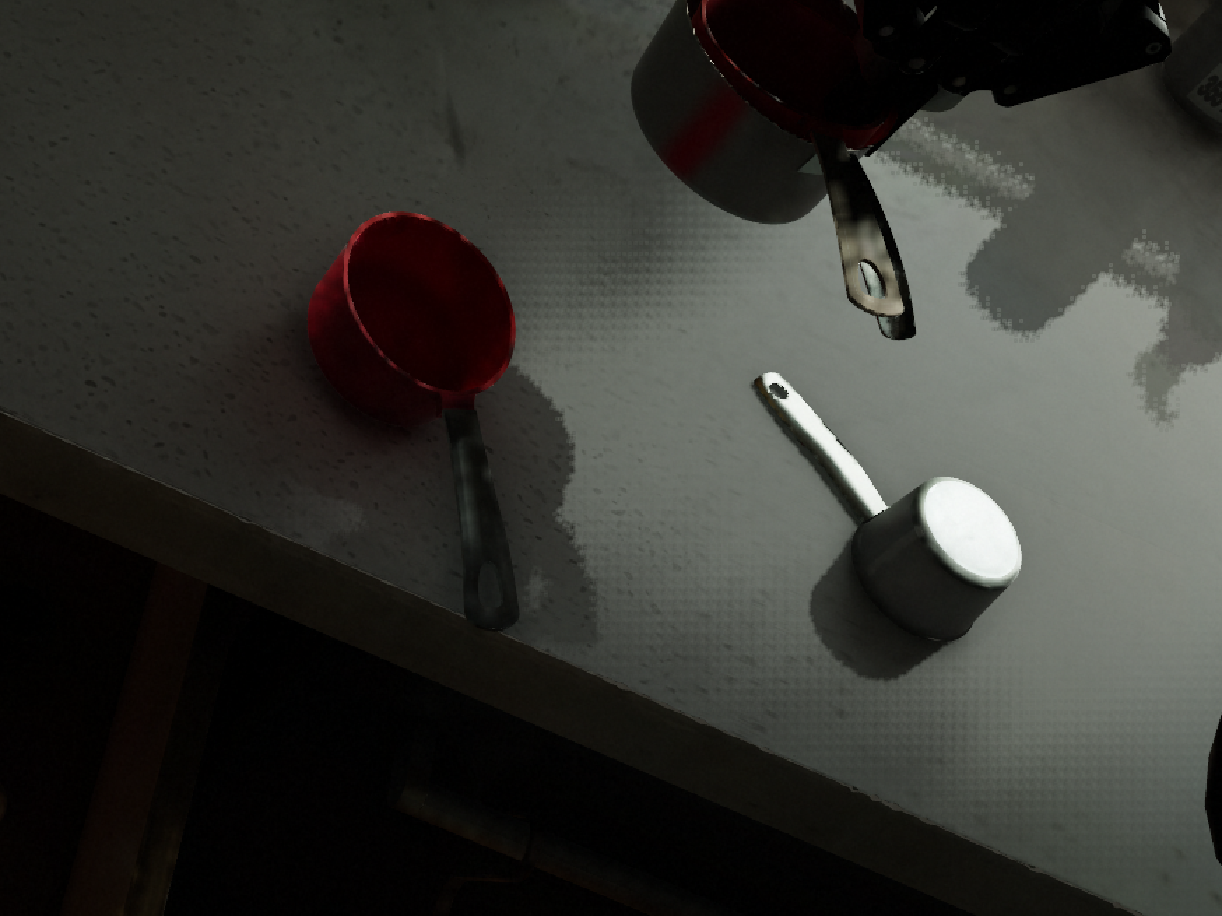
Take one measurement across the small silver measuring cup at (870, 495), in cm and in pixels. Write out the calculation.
Physical size ≈ 11.7 cm
Edges: (759, 394), (989, 604)
Apparent size = √((989 − 759)² + (604 − 394)²) = 311 px
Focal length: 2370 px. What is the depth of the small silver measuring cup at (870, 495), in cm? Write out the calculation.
Distance from the camera = focal length × physical size ÷ apparent size = 2370 × 11.7 ÷ 311 = 89.2 cm
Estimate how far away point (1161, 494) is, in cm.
97.2
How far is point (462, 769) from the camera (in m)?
0.833
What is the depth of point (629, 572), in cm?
79.7
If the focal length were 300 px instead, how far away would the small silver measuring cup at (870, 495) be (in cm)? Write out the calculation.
Distance from the camera = focal length × physical size ÷ apparent size = 300 × 11.7 ÷ 311 = 11.3 cm
